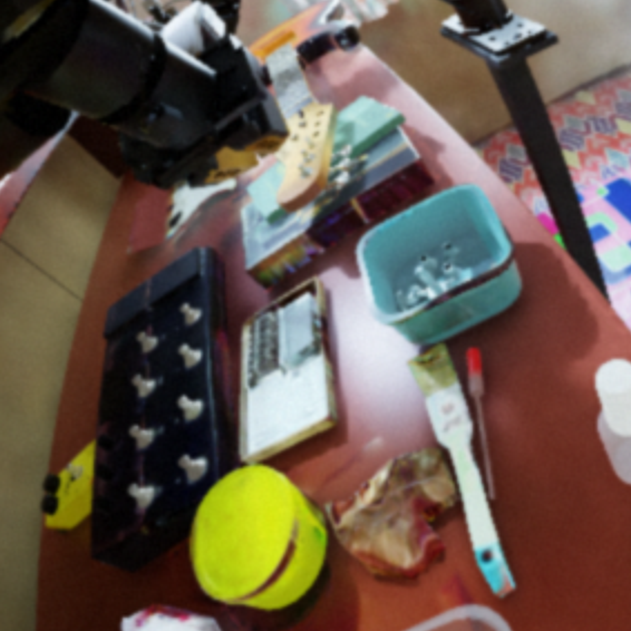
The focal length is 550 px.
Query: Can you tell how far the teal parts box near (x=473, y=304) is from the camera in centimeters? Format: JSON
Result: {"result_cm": 34.6}
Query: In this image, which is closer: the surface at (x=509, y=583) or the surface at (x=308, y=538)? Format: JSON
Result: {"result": "surface at (x=509, y=583)"}
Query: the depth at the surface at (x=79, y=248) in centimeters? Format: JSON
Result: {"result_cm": 107.6}
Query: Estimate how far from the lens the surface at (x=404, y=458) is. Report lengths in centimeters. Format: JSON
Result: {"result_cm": 32.5}
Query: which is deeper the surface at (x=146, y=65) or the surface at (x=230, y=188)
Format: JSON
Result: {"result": "surface at (x=230, y=188)"}
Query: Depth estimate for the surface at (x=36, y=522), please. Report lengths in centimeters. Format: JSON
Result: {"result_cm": 62.0}
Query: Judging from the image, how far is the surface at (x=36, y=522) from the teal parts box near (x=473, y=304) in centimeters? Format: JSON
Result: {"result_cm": 60.6}
